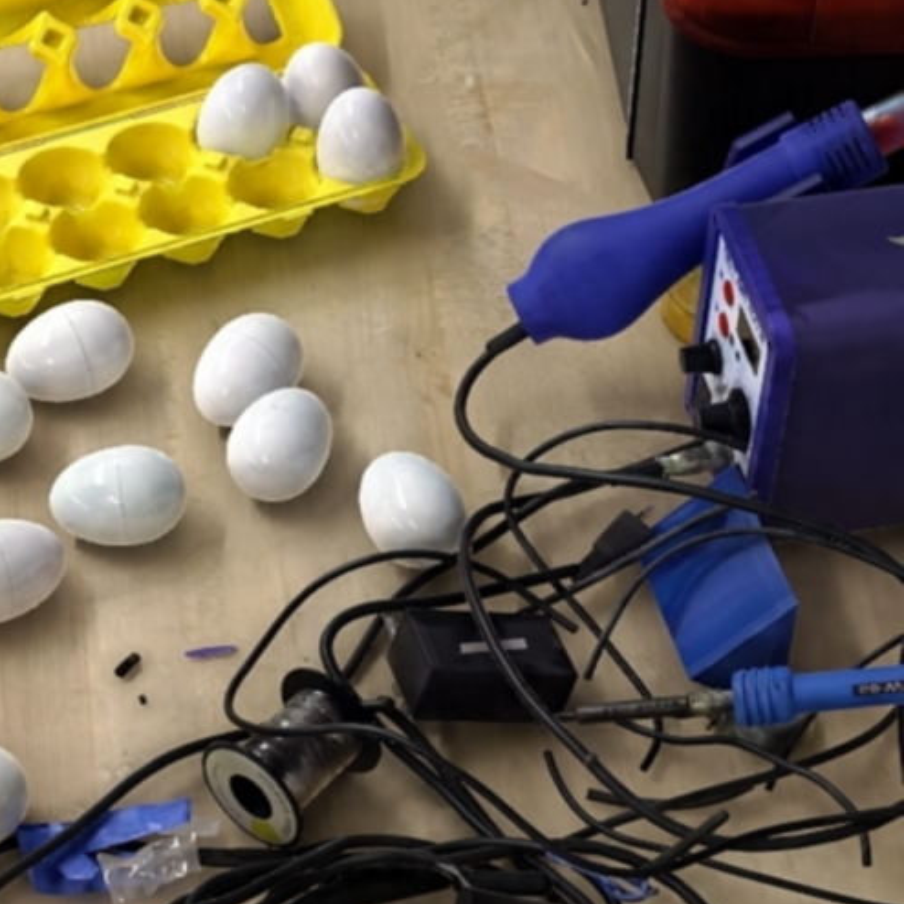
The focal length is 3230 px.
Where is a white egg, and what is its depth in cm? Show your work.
Position in the image: (284, 449)
Opposite edges: (239, 485), (322, 402)
Span in pixels = sqrt((322 - 239)^2 + (485 - 402)^2) = 117 px
True span: about 5.6 cm
Distance = focal length * true span / span in pixels = 3230 * 5.6 / 117 = 154.6 cm
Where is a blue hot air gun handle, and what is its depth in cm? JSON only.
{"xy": [590, 258], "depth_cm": 149.4}
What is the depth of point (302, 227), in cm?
163.3
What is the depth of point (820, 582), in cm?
147.6
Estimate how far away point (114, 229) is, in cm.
160.3
